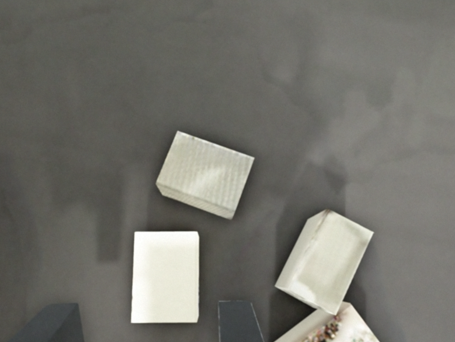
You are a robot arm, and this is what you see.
### Looking at the image, is the surface at [222, 188] situated on the gripper's left or right?
Right

### Is the arm lined up on the loose cream connector block near [178, 269], give or take 2 centimetres? Reply YES or NO.
YES

### In gripper-forward terms, how far away is the loose cream connector block near [178, 269] from the tips?
1.7 centimetres

### My fingers vs the surface at [171, 194]: how far apart, left to right?
Right: 0.2 centimetres

### How far is the surface at [222, 188] in front of your fingers, counting only the gripper's forward direction?
2.6 centimetres

